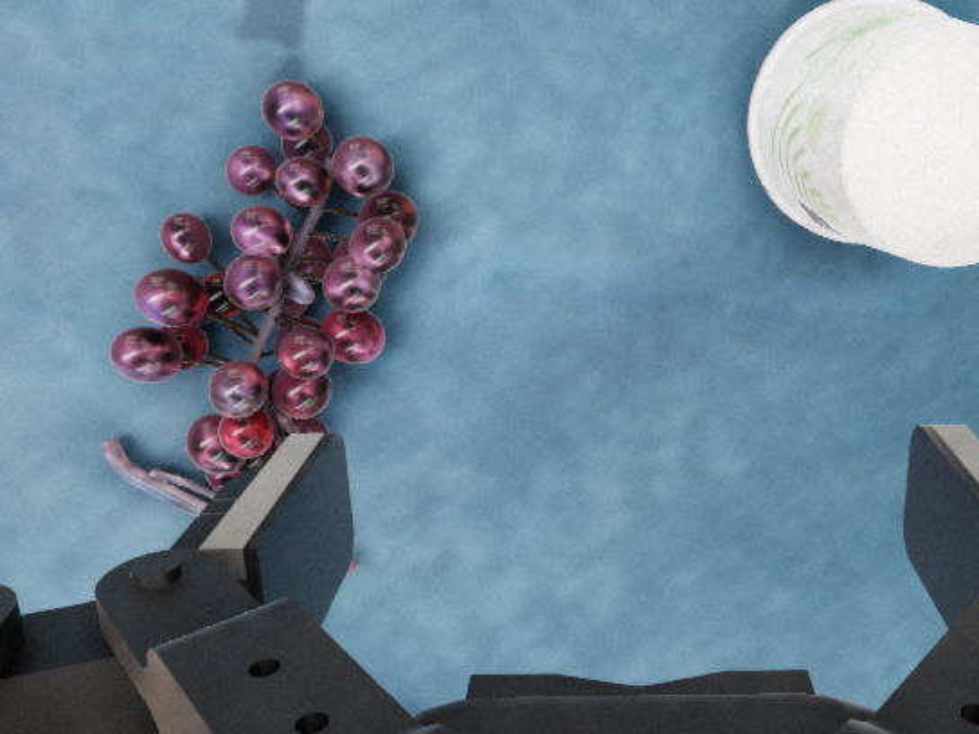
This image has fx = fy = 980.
- The white paper cup located at (882,74), relative to the gripper: left side or right side?
[a] left
[b] right
- [b]
- Q: how far are the fingertips from the spot at (771,171)?
[a] 25.0 inches
[b] 6.3 inches
[c] 10.0 inches
[d] 15.8 inches
- [b]
- Is my end effector aligned on the spot at (889,371) inside 2 inches?
[a] Yes
[b] No
- [b]
- In the direction the gripper is pointing, how far off is the white paper cup located at (882,74)?
[a] 3.3 inches
[b] 4.8 inches
[c] 2.2 inches
- [a]
- How much more must the gripper move forward for its fingers to be level with the spot at (889,371)?
[a] 6.6 inches
[b] 3.4 inches
[c] 25.1 inches
[d] 12.9 inches
- [a]
